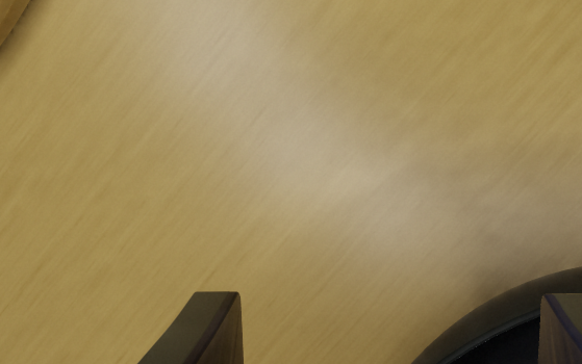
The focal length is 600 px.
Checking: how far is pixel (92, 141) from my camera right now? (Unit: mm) 209 mm
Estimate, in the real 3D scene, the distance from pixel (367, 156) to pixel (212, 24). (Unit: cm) 6.5 cm
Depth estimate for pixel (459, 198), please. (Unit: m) 0.183 m
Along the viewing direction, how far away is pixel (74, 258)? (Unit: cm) 21.8 cm
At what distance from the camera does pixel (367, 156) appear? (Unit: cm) 18.7 cm
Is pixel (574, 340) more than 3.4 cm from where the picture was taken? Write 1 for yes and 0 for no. 1
